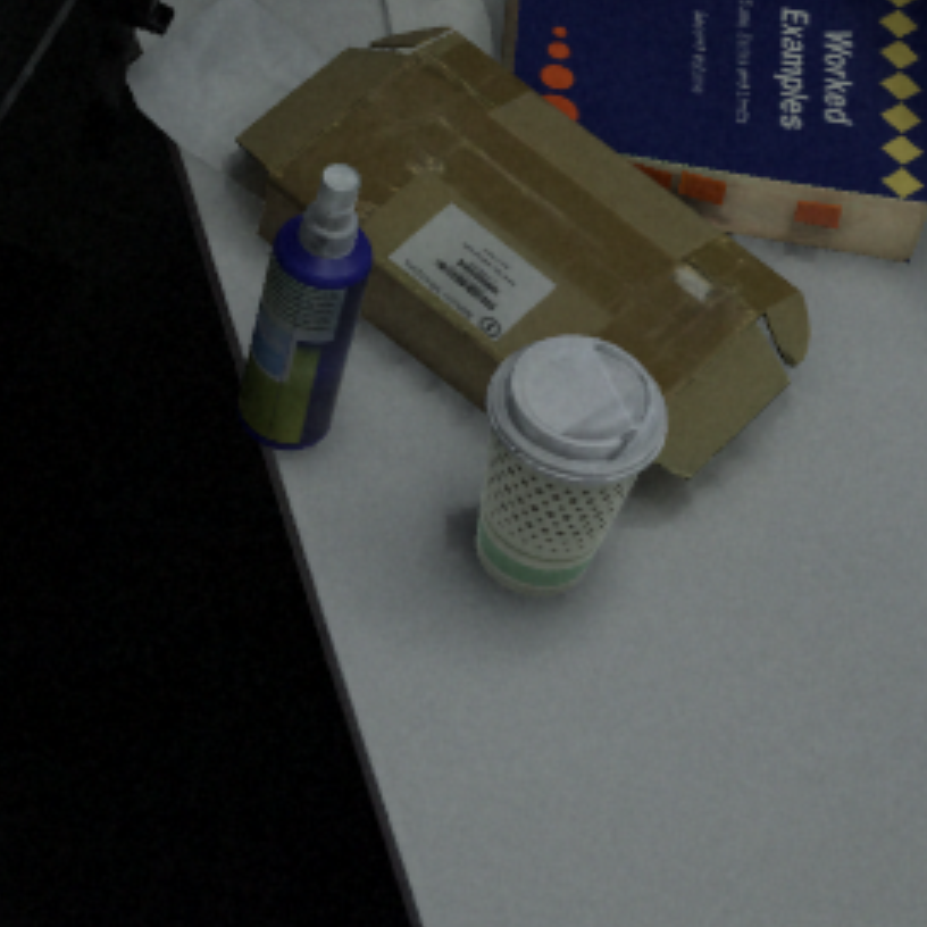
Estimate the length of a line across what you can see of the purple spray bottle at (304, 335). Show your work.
True span ≈ 4.9 cm
Endpoints: (256, 323), (350, 347)
Span in the image = √((350 - 256)² + (347 - 323)²) = 97 px
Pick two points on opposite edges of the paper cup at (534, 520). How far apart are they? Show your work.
True span ≈ 6.4 cm
Endpoints: (481, 504), (602, 541)
Span in the image = √((602 - 481)² + (541 - 504)²) = 127 px
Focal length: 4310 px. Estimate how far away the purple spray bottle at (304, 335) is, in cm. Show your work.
Distance = focal length · true span / span in the image = 4310 · 4.9 / 97 = 217.7 cm
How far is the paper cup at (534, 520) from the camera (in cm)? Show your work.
Distance = focal length · true span / span in the image = 4310 · 6.4 / 127 = 217.2 cm
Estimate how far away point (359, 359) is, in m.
2.30
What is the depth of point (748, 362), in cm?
227.4
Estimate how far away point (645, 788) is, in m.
2.15
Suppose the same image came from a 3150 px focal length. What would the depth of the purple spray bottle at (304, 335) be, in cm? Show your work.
Distance = focal length · true span / span in the image = 3150 · 4.9 / 97 = 159.1 cm
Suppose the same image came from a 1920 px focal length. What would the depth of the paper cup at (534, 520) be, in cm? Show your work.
Distance = focal length · true span / span in the image = 1920 · 6.4 / 127 = 96.8 cm
